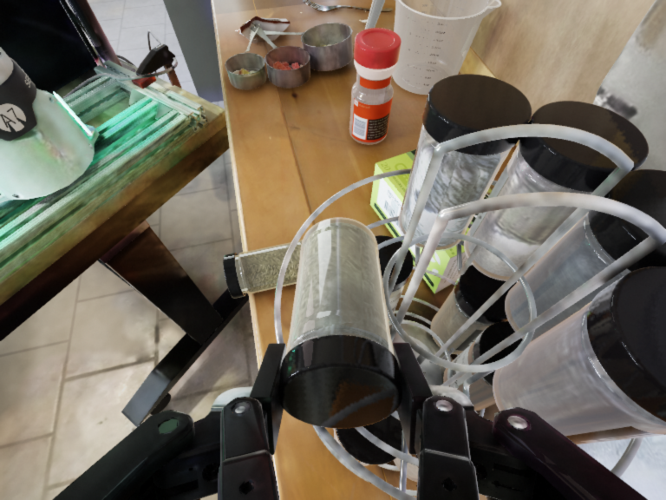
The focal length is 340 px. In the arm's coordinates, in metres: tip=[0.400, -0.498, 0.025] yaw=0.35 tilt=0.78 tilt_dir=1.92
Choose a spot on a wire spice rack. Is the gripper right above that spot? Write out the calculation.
Wire spice rack: pixel (432, 371)
Going straight down, the gripper lands at: (338, 367)
Offset right in the picture ≈ 0.088 m
Offset up in the picture ≈ 0.033 m
Picture right, in the arm's axes = (cos(yaw), sin(yaw)) = (cos(0.35), sin(0.35)) = (0.939, 0.343)
Picture up, in the arm's axes = (-sin(yaw), cos(yaw)) = (-0.343, 0.939)
Move = offset right × picture right + offset up × picture up = 0.088 × (0.939, 0.343) + 0.033 × (-0.343, 0.939) = (0.071, 0.061) m
Goal = tip + move = (0.400, -0.498) + (0.071, 0.061) = (0.471, -0.437) m
Distance to move = √(0.071² + 0.061²) = 0.094 m
Lined up (within 0.02 m)? 0.094 ≥ 0.02, so no
